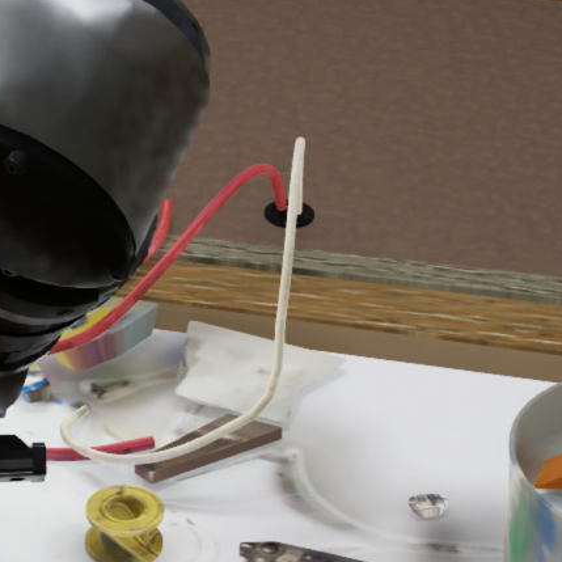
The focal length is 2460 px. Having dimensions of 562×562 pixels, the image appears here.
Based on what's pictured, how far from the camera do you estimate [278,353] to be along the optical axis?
99.6 cm

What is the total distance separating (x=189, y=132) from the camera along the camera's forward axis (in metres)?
0.634

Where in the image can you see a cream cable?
(292, 214)

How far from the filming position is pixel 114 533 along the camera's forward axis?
3.139 ft

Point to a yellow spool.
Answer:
(127, 533)

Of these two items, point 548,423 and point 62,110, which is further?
point 548,423

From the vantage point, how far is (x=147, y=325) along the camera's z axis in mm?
1098

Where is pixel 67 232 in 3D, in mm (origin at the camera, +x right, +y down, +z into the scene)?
(-52, -12, 604)

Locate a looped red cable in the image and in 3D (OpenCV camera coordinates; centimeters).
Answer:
(261,168), at (-0.9, -5.1, 111.4)

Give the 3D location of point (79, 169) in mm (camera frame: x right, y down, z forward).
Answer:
(-49, -27, 597)

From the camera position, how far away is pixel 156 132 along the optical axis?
61.6cm

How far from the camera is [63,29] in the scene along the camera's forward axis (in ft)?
1.965

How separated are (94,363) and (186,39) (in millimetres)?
468

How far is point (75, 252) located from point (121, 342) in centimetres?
47.6

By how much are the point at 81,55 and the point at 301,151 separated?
445mm

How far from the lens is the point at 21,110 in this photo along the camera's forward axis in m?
0.592

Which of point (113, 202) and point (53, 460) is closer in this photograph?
point (113, 202)

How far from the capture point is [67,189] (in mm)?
596

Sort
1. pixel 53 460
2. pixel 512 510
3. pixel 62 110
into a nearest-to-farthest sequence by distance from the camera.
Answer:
pixel 62 110 < pixel 512 510 < pixel 53 460

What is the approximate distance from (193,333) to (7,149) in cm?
50.5
